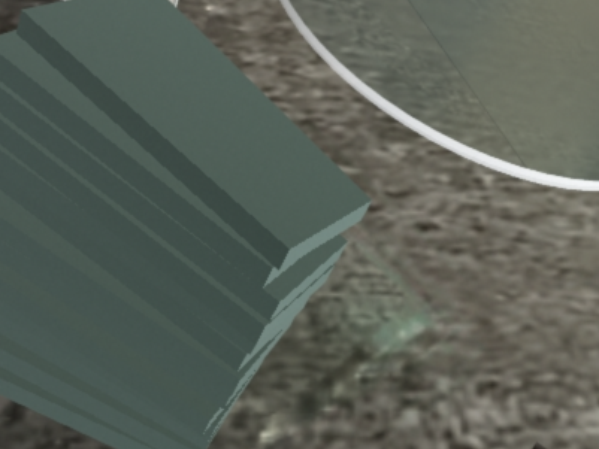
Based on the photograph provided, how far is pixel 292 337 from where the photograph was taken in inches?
9.74

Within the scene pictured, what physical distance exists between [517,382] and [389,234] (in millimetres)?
53

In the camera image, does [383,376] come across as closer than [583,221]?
Yes

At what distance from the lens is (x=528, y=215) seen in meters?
0.316

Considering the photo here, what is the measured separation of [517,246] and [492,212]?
14 mm

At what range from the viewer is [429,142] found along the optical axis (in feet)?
1.065

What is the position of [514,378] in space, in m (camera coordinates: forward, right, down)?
(0.265, 0.055, 0.039)

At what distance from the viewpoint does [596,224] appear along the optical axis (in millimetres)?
326

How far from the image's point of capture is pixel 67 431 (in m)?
0.209

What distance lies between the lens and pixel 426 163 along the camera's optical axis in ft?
1.038

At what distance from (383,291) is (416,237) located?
1.04 inches

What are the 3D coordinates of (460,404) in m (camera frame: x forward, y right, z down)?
(0.252, 0.039, 0.044)

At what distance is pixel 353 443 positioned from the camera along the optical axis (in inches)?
9.13

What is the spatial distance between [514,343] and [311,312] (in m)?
0.057

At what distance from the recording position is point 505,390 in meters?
0.261

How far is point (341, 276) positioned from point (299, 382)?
0.127 ft

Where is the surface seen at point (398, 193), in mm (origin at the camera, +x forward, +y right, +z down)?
(301, 28, -9)

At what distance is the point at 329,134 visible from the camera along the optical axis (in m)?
0.309

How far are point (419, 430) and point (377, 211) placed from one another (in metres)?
0.072
